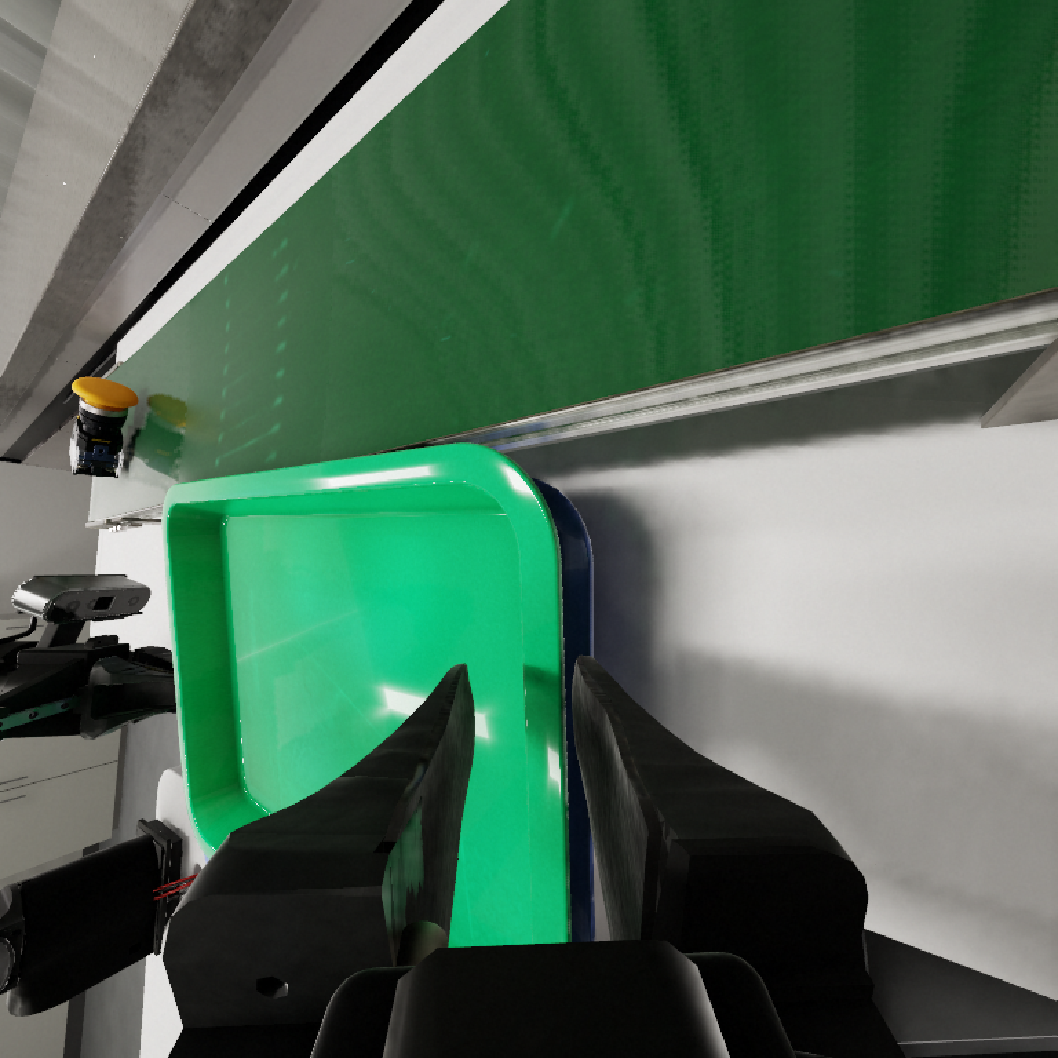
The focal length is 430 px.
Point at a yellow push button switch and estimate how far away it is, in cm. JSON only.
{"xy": [97, 419], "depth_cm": 33.8}
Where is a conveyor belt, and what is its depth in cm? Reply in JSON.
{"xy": [905, 353], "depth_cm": 9.1}
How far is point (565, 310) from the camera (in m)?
0.12
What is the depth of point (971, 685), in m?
0.12
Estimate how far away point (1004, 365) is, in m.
0.12
